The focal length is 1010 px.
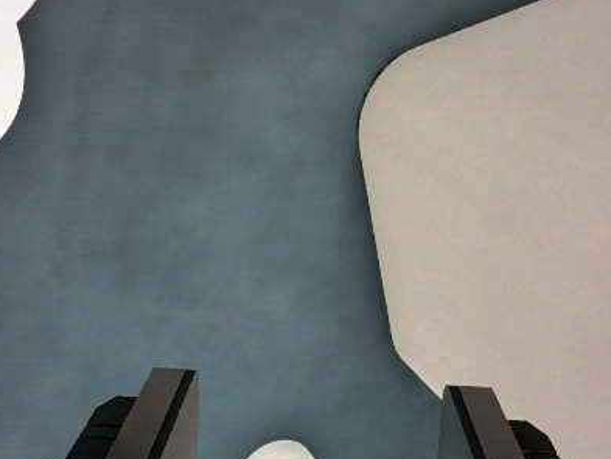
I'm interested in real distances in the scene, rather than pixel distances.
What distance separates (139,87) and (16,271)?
64mm

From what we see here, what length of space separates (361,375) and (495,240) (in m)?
0.118

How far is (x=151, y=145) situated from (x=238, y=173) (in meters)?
0.031

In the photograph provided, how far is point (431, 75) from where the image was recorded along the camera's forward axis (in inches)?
11.87

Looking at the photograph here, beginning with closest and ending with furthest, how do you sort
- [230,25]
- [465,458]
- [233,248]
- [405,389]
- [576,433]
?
[465,458], [576,433], [230,25], [233,248], [405,389]

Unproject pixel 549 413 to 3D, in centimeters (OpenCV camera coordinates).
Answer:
(6.5, 4.9, 27.3)

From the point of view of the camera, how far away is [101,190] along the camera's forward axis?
0.960 feet

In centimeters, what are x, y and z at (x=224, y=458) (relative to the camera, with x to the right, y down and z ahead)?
(-2.8, 8.0, 35.3)

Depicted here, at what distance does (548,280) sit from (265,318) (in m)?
0.116

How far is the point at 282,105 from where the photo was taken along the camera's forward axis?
31.0cm

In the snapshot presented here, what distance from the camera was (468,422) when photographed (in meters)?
0.139

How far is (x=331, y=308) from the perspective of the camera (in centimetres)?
34.9

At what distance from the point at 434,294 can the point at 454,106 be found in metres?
0.062

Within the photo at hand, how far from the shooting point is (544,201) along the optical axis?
0.805ft

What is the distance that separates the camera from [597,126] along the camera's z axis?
0.248 meters

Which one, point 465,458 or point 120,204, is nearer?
point 465,458

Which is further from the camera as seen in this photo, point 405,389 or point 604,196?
point 405,389

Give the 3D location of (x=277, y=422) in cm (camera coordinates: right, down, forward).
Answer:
(-1.0, 6.8, 35.8)

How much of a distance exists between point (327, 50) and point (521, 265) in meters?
0.095

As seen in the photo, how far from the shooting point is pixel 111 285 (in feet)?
1.004

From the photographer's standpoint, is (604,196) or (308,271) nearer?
(604,196)

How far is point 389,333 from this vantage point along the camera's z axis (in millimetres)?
366

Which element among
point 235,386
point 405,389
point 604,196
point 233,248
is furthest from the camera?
point 405,389
